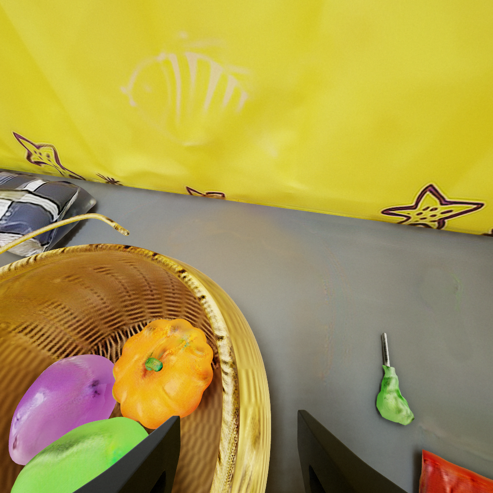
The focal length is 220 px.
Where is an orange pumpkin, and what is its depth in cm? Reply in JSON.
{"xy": [175, 384], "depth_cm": 16.7}
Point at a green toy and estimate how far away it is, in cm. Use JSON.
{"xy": [386, 403], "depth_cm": 19.2}
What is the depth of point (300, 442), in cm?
7.6
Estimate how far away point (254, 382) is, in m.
0.122
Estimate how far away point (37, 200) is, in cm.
32.6
